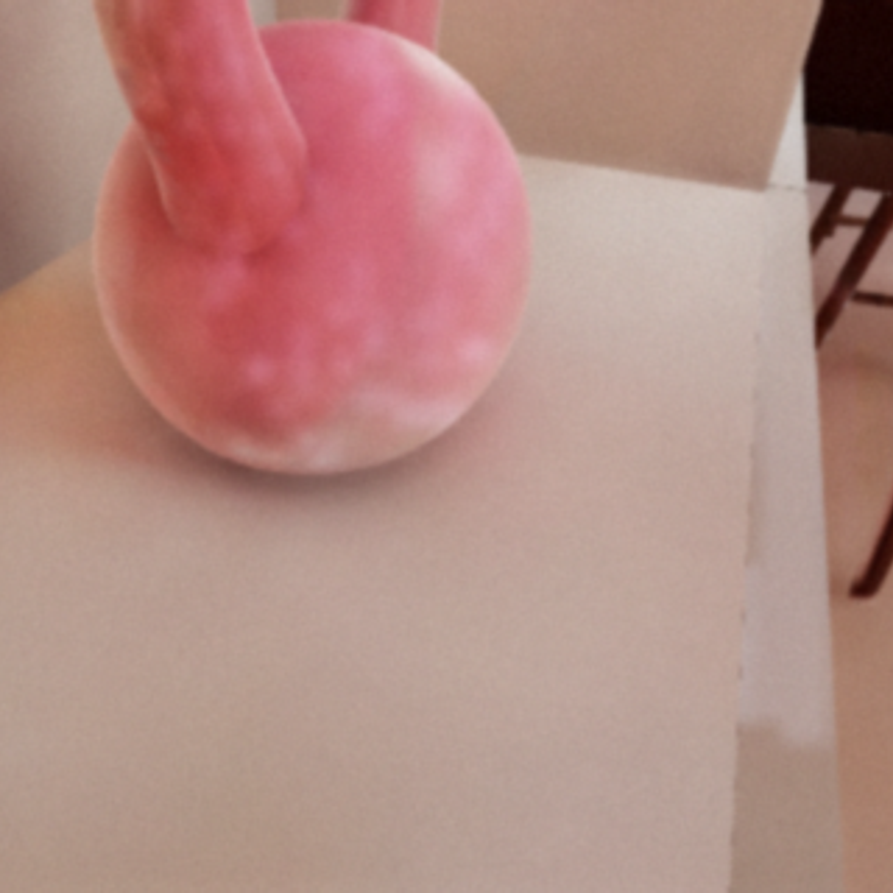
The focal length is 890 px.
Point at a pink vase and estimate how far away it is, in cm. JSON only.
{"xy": [311, 171], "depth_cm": 19.5}
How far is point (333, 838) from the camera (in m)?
0.167
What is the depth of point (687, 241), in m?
0.393
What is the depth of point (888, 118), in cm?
89.6
